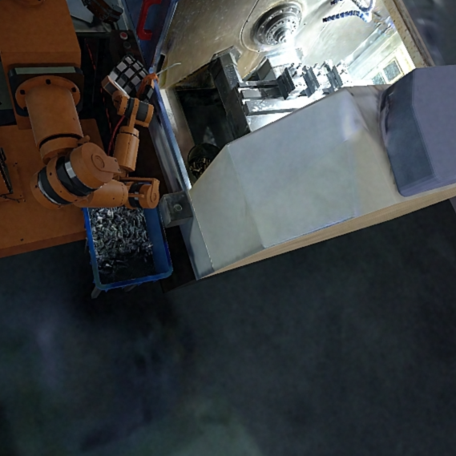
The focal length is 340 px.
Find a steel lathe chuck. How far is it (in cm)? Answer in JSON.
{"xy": [272, 30], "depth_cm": 136.9}
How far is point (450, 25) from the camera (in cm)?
113.4
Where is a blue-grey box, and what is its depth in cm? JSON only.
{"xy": [446, 122], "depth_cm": 79.7}
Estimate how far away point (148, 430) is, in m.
1.728
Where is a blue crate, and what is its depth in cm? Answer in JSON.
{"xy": [124, 259], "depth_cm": 131.2}
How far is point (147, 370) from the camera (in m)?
1.809
